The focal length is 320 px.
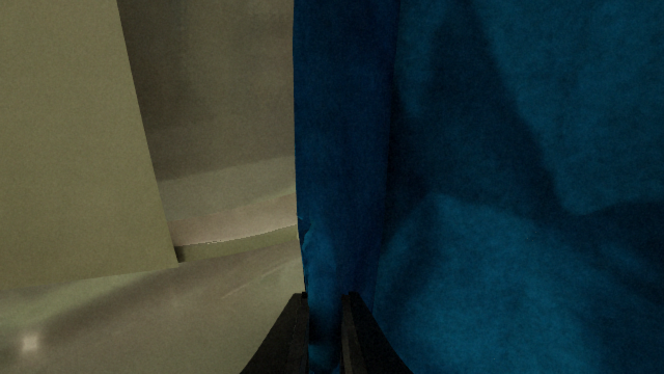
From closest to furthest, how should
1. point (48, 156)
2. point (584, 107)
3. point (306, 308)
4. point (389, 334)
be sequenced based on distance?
1. point (306, 308)
2. point (584, 107)
3. point (389, 334)
4. point (48, 156)

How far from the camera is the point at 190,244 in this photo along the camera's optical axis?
313 millimetres

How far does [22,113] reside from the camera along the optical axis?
19.7cm

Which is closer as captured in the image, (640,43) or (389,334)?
(640,43)

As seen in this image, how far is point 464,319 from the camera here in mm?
150

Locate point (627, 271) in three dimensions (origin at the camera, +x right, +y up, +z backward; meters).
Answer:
(0.099, -0.028, -0.106)

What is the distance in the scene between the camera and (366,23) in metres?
0.110

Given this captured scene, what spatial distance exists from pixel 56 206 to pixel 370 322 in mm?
273

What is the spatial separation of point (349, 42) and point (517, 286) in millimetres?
123

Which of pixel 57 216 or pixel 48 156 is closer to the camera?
pixel 48 156

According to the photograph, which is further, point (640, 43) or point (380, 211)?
point (380, 211)

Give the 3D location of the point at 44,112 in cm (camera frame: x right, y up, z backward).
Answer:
(-18.2, 4.7, -20.0)

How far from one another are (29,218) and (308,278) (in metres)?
0.267

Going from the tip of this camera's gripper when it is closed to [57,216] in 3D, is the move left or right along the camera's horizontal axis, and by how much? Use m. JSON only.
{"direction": "left", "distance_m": 0.210}

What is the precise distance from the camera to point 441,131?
0.130m

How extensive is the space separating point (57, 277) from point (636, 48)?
0.399 m

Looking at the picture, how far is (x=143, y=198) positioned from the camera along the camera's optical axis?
0.258m

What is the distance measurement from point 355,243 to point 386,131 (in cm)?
5.0

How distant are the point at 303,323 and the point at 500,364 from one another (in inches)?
5.05

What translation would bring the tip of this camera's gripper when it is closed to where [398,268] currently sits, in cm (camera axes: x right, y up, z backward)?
(3.4, -0.3, -5.8)

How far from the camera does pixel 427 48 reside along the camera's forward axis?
0.125 metres

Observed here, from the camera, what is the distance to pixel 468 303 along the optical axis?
147mm

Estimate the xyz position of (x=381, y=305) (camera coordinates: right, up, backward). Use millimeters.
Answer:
(25, -60, -161)

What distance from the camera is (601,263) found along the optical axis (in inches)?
4.41

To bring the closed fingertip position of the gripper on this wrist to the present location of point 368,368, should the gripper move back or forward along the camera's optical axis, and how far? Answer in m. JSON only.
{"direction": "back", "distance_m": 0.038}

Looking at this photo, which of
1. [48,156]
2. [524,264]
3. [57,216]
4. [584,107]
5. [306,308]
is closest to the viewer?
[306,308]

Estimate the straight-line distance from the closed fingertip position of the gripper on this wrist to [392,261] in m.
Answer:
0.065
